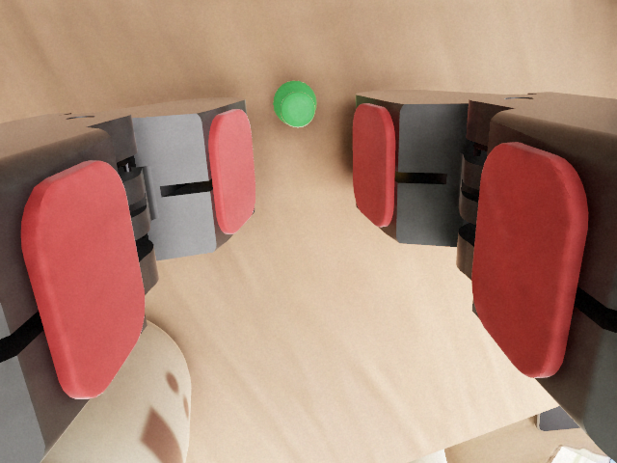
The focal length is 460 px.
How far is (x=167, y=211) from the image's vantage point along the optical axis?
0.122 meters

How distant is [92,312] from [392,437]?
198 millimetres

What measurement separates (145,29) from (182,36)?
1.2 cm

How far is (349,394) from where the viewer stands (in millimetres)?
218

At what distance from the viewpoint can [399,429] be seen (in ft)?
0.750

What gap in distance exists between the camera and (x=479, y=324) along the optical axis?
0.687 ft

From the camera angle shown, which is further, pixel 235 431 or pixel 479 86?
pixel 235 431

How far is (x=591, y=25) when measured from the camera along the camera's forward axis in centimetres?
16.6

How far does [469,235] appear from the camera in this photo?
0.376 ft

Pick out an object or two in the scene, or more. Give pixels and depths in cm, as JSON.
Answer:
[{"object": "green pin magnet", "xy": [302, 108], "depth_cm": 14.8}]

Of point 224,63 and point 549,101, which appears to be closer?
point 549,101

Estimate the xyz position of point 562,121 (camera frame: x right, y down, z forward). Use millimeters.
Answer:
(39, -17, 71)

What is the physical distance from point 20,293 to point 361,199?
106 mm

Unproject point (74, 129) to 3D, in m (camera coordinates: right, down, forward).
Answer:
(-0.042, -0.018, 0.084)

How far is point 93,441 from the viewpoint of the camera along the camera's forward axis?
127 mm

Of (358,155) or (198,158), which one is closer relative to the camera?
(198,158)

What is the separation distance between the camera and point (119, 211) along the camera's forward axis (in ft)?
0.260
